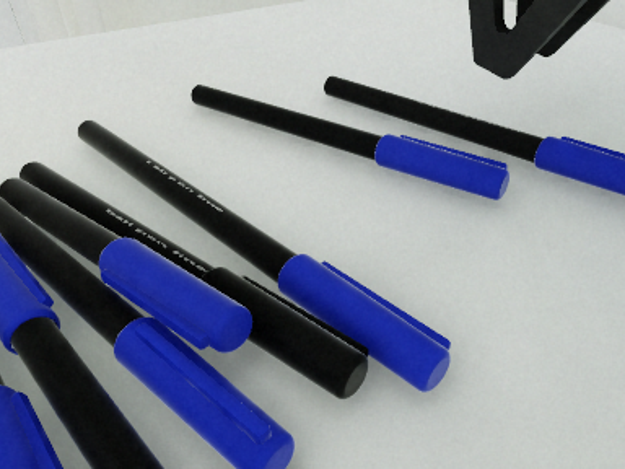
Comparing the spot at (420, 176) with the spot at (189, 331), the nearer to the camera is the spot at (189, 331).
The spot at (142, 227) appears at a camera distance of 15 centimetres.
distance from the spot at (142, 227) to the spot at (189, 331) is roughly 5 centimetres
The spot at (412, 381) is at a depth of 11 centimetres.
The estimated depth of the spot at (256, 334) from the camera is 11 centimetres.
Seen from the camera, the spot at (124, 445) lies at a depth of 9 centimetres.
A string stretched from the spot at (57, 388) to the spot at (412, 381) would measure 7 centimetres.
